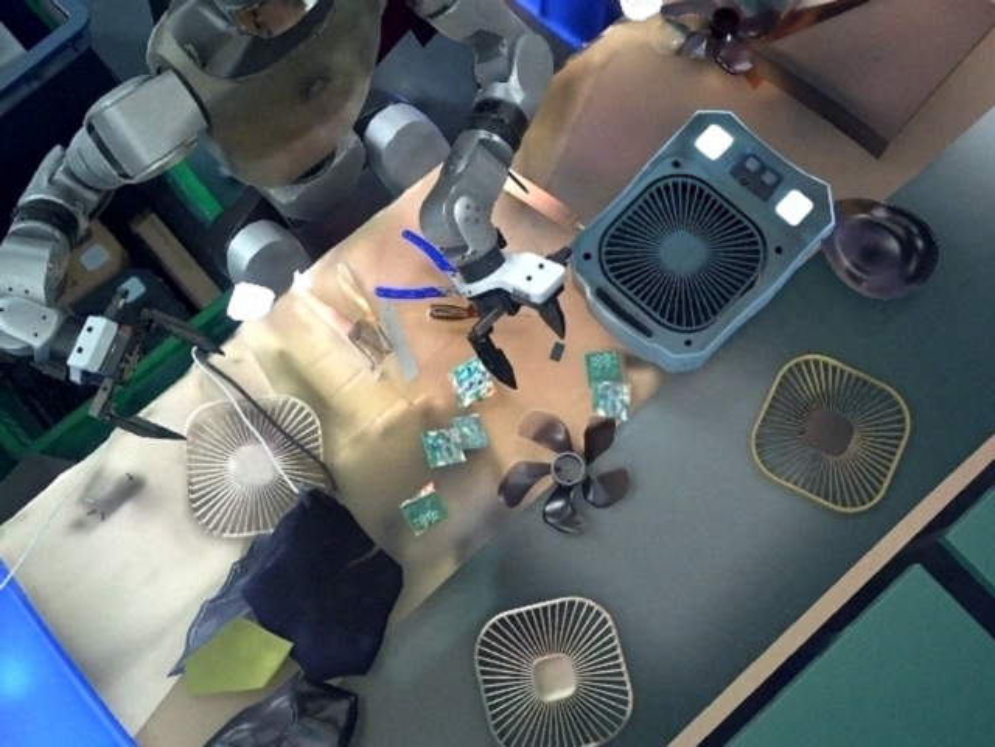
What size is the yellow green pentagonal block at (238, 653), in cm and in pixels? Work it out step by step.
Physical size ≈ 11.1 cm
Edges: (185, 658), (290, 649)
Size in pixels = sqrt((290 - 185)^2 + (658 - 649)^2) = 105 px
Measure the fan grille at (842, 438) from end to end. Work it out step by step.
Physical size ≈ 15.5 cm
Edges: (765, 402), (896, 464)
Size in pixels = sqrt((896 - 765)^2 + (464 - 402)^2) = 145 px
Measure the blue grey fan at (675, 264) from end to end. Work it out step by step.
Physical size ≈ 28.1 cm
Edges: (609, 334), (780, 156)
Size in pixels = sqrt((780 - 609)^2 + (334 - 156)^2) = 247 px
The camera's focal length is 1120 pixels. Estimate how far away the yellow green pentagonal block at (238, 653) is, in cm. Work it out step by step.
Distance = focal length * physical size / size in pixels = 1120 * 11.1 / 105 = 118.4 cm
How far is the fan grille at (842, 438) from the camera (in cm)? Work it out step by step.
Distance = focal length * physical size / size in pixels = 1120 * 15.5 / 145 = 119.7 cm
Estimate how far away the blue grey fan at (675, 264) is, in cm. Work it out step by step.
Distance = focal length * physical size / size in pixels = 1120 * 28.1 / 247 = 127.4 cm
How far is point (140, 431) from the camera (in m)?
1.04
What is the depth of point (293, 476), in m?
1.23
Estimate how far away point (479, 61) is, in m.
1.16
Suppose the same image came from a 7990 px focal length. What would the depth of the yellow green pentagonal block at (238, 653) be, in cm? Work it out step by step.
Distance = focal length * physical size / size in pixels = 7990 * 11.1 / 105 = 844.7 cm
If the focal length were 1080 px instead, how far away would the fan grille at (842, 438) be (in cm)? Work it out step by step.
Distance = focal length * physical size / size in pixels = 1080 * 15.5 / 145 = 115.4 cm
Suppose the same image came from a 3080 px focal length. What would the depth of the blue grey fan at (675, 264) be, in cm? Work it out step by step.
Distance = focal length * physical size / size in pixels = 3080 * 28.1 / 247 = 350.4 cm
